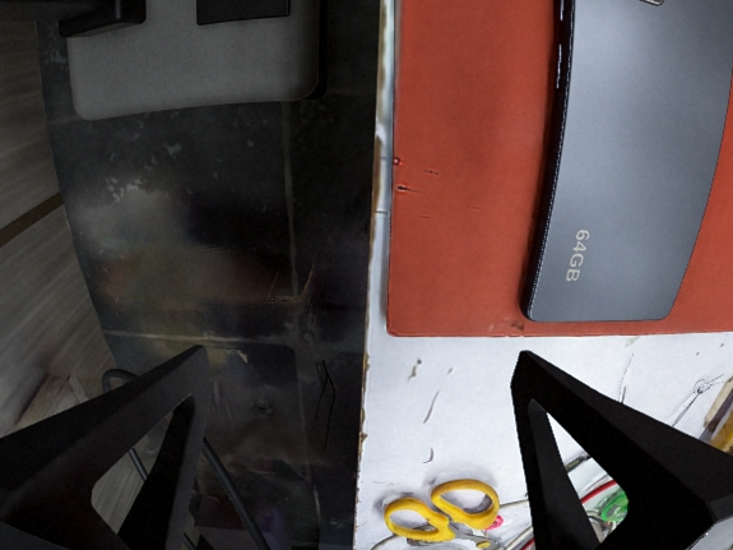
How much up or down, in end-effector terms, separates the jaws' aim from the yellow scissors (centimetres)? down by 16.6
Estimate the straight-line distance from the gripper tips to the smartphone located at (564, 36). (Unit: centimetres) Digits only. 11.9
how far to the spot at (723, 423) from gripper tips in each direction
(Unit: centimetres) right by 24.8 / down by 10.0 / forward by 3.9
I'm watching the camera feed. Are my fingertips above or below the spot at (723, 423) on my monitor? above
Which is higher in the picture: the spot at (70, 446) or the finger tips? the finger tips
